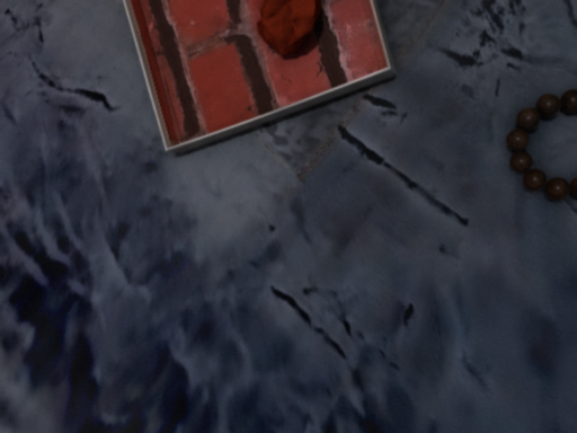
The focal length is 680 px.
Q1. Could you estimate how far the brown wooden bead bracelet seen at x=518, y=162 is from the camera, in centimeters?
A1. Roughly 59.6 centimetres

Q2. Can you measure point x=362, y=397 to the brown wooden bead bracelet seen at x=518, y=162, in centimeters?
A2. Roughly 26.7 centimetres

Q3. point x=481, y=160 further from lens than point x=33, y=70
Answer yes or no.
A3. No

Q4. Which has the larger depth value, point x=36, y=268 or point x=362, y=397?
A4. Point x=36, y=268

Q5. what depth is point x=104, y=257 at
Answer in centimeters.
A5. Roughly 75.1 centimetres

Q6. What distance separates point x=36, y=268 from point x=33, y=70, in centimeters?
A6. Roughly 22.4 centimetres

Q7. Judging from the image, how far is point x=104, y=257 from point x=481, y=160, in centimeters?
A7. Roughly 41.1 centimetres

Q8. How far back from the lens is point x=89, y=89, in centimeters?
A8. Roughly 74.8 centimetres

